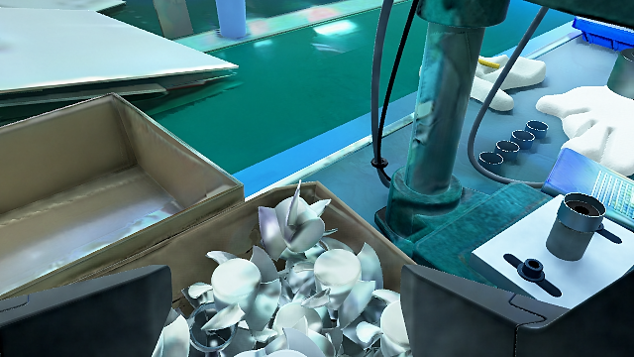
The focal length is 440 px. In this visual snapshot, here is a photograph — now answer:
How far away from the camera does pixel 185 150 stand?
0.311 meters

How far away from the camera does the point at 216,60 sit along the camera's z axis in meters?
0.578

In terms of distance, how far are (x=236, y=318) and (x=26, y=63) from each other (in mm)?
411

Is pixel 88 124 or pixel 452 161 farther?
pixel 88 124

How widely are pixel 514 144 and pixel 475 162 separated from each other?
72 mm

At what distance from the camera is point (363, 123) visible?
49.3cm

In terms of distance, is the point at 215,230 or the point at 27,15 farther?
the point at 27,15

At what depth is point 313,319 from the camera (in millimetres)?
215

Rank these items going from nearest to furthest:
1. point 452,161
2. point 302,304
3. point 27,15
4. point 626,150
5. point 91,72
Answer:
point 302,304
point 452,161
point 626,150
point 91,72
point 27,15

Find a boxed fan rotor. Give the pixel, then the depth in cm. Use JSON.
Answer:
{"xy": [352, 272], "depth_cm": 21.6}

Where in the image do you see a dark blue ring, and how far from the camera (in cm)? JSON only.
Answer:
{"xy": [510, 147], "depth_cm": 44.6}

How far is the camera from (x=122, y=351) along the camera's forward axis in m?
0.083

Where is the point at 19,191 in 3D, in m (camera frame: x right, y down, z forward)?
(-0.243, 0.011, 0.360)

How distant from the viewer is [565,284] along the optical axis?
0.794 ft

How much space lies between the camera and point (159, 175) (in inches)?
14.83

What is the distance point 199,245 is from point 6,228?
8.23 inches

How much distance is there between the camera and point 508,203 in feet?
1.040

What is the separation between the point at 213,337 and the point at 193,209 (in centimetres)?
7.0

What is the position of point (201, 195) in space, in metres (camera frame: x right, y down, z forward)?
(-0.084, 0.013, 0.321)
